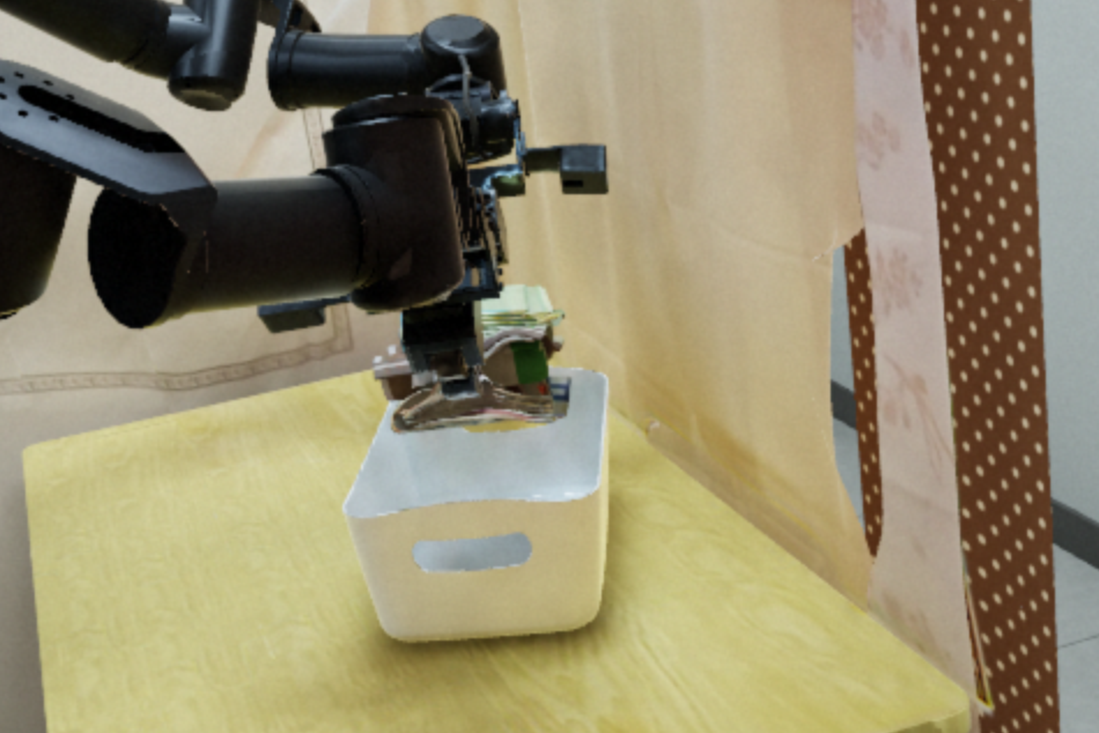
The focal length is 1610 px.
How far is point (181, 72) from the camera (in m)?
1.55
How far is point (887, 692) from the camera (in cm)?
109.1
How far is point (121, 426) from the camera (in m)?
1.87
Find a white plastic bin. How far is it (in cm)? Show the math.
Position in the image: (454, 560)
Edges: (345, 502), (608, 502)
Span in pixels = 608 - 345 = 263 px
Physical span: about 20.8 cm
Depth = focal length * physical span / span in pixels = 1610 * 20.8 / 263 = 127.3 cm
